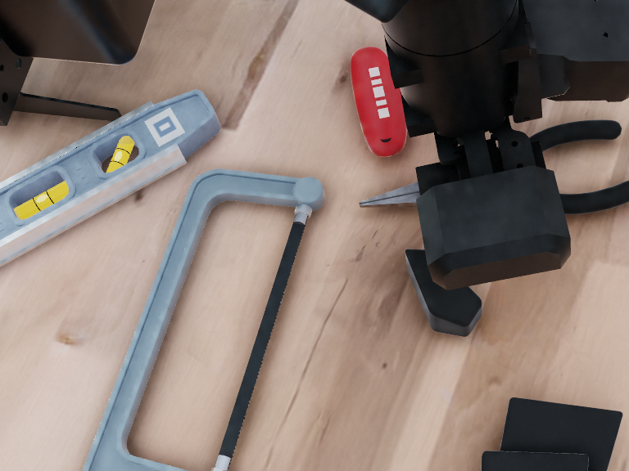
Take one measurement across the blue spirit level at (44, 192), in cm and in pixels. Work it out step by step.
Real size ≈ 4.5 cm
Endpoints: (30, 166), (65, 230)
Size in pixels = √((65 − 30)² + (230 − 166)²) = 73 px
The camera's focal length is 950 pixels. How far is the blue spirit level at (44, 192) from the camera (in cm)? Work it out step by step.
Distance = focal length × real size / size in pixels = 950 × 4.5 / 73 = 58.6 cm
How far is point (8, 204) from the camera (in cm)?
56.4
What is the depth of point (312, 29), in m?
0.611
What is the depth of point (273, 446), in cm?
49.5
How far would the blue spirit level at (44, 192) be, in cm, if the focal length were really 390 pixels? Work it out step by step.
Distance = focal length × real size / size in pixels = 390 × 4.5 / 73 = 24.0 cm
